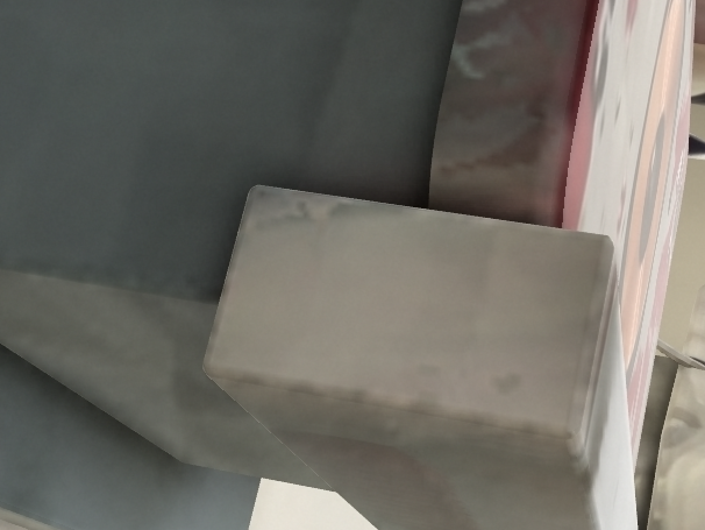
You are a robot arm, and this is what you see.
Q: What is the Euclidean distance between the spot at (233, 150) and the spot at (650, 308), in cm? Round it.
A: I get 11 cm.
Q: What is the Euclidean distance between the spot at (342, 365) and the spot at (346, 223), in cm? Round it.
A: I get 1 cm.
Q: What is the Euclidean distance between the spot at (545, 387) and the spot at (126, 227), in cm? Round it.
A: I get 4 cm.
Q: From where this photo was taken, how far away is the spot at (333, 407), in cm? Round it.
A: 9 cm.
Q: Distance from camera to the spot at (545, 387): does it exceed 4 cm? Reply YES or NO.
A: YES.
